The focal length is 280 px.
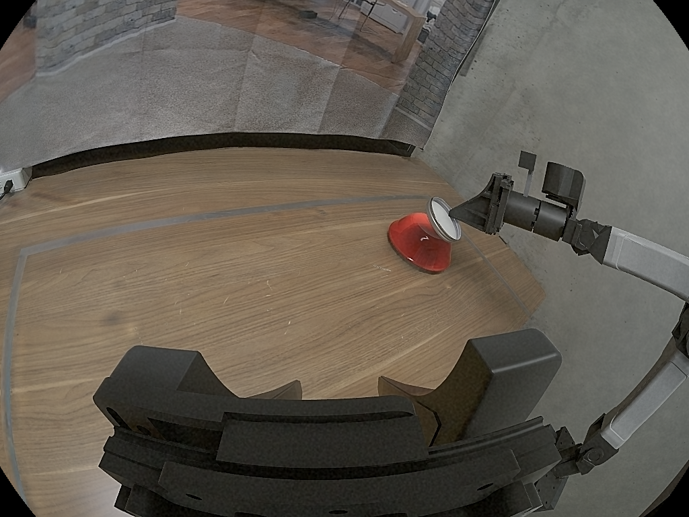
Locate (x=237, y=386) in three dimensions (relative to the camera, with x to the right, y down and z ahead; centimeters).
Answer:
(-13.1, 15.5, 29.6)

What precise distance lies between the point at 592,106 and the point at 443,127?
59.6cm

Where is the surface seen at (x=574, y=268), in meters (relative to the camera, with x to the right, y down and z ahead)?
(0.732, 0.033, 0.672)

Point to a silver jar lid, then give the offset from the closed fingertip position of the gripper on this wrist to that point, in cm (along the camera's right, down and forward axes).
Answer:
[437,213], offset (16.3, -15.1, 30.9)

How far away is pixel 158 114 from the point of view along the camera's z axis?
428 mm

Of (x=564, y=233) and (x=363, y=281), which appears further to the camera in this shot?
(x=363, y=281)

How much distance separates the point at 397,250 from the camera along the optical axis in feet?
1.868

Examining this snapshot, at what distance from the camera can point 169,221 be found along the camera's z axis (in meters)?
0.416

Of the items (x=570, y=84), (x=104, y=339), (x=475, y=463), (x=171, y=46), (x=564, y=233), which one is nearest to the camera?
(x=475, y=463)

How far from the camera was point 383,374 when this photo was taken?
1.248 feet

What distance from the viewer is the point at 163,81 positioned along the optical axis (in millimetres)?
386

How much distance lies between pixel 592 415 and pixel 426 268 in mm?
905

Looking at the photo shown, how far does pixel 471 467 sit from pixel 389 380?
10.7 cm

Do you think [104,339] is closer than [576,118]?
Yes

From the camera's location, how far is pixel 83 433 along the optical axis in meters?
0.168

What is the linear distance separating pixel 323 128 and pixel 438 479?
0.768 metres

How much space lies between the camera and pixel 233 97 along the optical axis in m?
0.505

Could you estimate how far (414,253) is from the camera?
0.554 m
